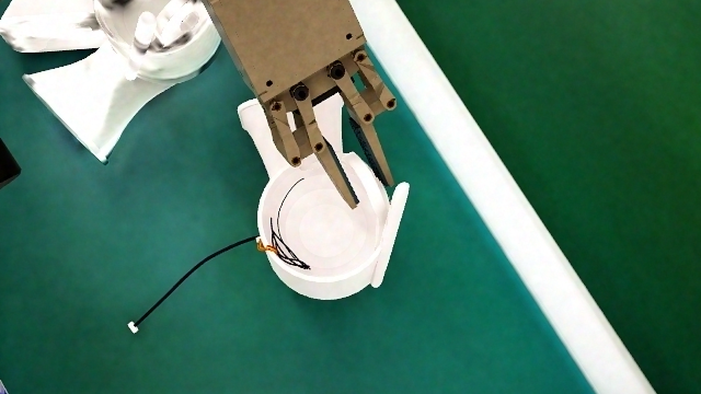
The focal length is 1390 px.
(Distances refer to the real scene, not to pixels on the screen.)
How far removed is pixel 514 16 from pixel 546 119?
0.097m

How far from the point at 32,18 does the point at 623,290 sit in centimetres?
54.0

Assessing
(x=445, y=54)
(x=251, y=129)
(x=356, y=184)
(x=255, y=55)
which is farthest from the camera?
(x=445, y=54)

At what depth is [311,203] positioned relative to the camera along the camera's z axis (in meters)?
1.066

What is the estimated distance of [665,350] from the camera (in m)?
1.162

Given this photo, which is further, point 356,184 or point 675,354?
point 675,354

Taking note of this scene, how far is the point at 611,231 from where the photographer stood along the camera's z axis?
3.882 ft

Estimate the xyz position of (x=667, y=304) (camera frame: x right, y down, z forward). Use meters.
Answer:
(0.267, 0.091, 1.170)

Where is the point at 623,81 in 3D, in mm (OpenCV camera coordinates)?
(238, -101, 1211)

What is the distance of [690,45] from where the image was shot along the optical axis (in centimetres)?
121.8

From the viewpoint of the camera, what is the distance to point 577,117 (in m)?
1.205

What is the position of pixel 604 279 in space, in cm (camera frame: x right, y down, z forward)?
(21.4, 7.0, 117.4)

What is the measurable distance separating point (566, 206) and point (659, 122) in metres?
0.112

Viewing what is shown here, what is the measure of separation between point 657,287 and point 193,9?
1.488ft

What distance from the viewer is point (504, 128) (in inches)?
47.36

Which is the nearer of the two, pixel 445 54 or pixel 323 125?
pixel 323 125

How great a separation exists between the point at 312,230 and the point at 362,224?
0.039m

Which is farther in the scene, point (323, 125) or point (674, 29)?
point (674, 29)

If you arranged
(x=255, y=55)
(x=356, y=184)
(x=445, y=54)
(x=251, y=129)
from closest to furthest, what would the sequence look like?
(x=255, y=55)
(x=356, y=184)
(x=251, y=129)
(x=445, y=54)

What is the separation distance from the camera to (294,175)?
104.1 cm

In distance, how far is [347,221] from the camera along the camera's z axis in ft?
3.496

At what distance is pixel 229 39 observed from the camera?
2.882ft

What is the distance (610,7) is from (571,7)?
35 millimetres
